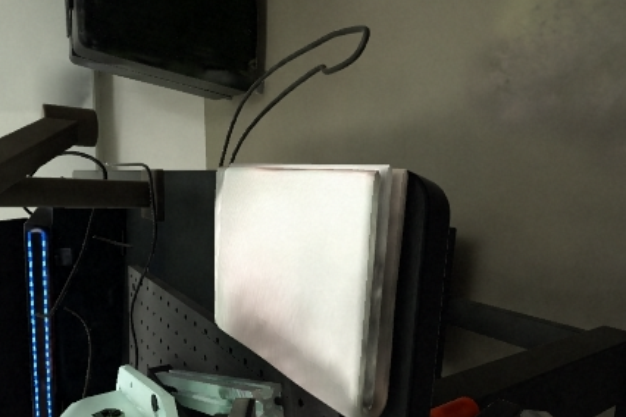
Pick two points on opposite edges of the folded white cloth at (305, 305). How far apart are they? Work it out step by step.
Actual span: about 12.7 cm
Edges: (301, 387), (312, 164)
Apparent span = sqrt((312 - 301)^2 + (387 - 164)^2) = 223 px
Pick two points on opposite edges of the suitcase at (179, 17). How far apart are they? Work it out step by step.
Actual span: about 63.6 cm
Edges: (64, 6), (256, 25)
Apparent span = sqrt((256 - 64)^2 + (25 - 6)^2) = 193 px
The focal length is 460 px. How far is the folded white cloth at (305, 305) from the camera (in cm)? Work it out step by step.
Distance from the camera = focal length * actual span / apparent span = 460 * 12.7 / 223 = 26.2 cm
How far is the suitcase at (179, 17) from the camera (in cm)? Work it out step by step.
Distance from the camera = focal length * actual span / apparent span = 460 * 63.6 / 193 = 151.6 cm
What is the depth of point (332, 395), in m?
0.241
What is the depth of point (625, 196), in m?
0.795
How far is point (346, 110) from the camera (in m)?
1.384
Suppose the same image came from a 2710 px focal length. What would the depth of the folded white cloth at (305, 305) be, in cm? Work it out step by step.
Distance from the camera = focal length * actual span / apparent span = 2710 * 12.7 / 223 = 154.3 cm
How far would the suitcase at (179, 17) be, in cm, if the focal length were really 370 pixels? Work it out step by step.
Distance from the camera = focal length * actual span / apparent span = 370 * 63.6 / 193 = 121.9 cm
